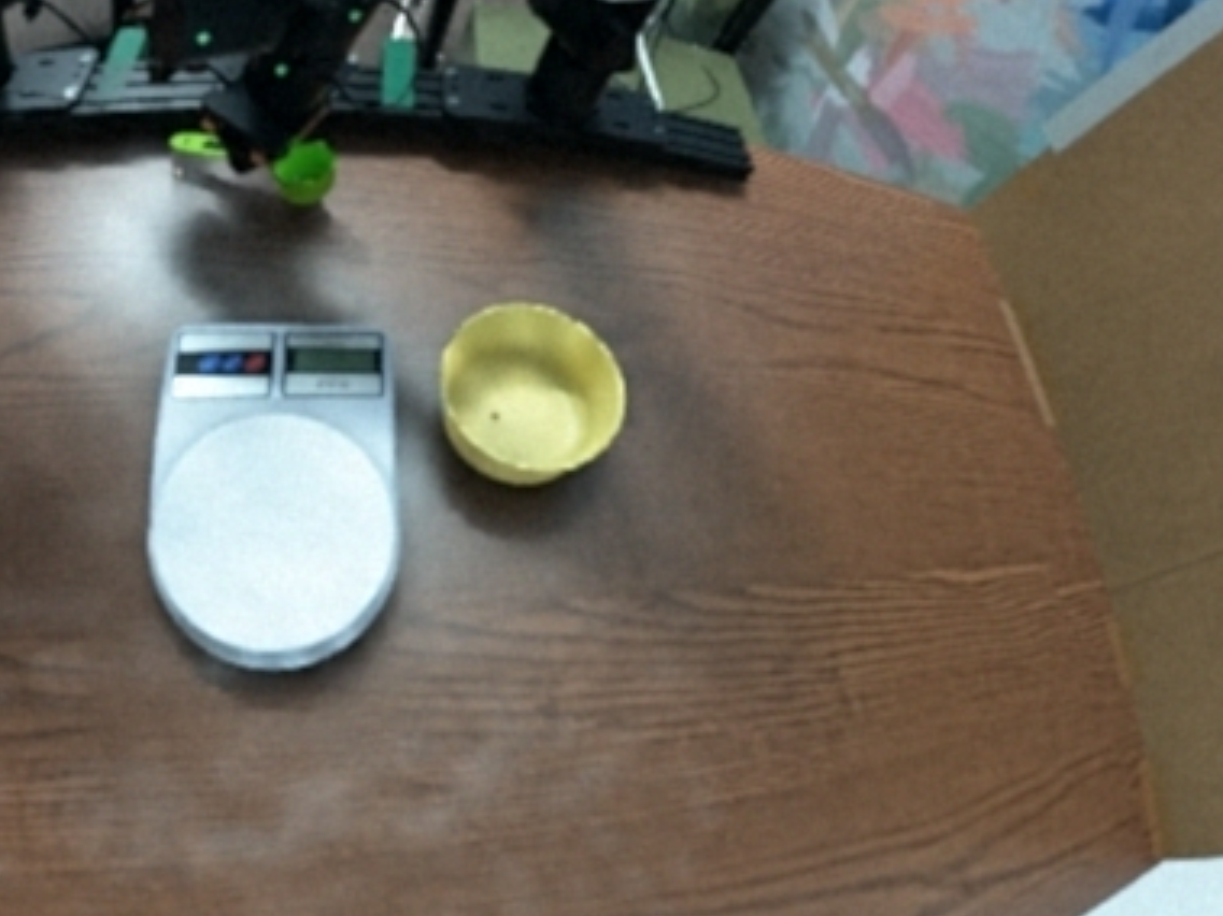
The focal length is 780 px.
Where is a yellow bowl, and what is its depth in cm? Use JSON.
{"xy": [553, 430], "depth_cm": 51.7}
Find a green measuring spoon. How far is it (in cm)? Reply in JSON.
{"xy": [304, 172], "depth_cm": 46.7}
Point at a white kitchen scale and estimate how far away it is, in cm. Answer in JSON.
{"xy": [227, 546], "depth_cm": 36.9}
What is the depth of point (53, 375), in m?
0.368
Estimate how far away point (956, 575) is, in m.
0.661
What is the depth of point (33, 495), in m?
0.348
